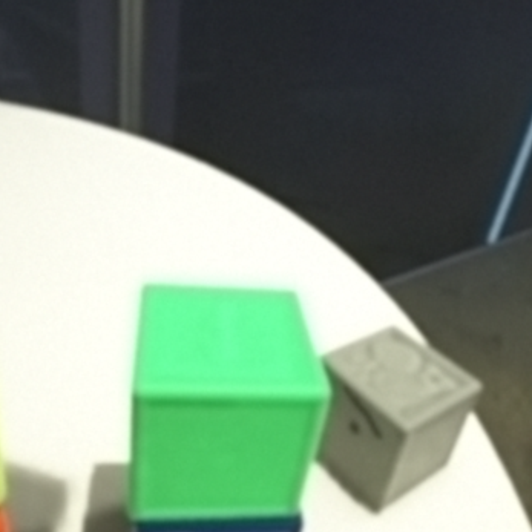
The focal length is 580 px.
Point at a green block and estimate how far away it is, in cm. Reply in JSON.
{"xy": [247, 442], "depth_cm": 16.2}
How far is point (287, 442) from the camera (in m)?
0.164
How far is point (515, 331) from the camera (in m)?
1.734
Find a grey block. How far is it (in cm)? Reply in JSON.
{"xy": [417, 413], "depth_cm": 23.2}
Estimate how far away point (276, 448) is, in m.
0.164
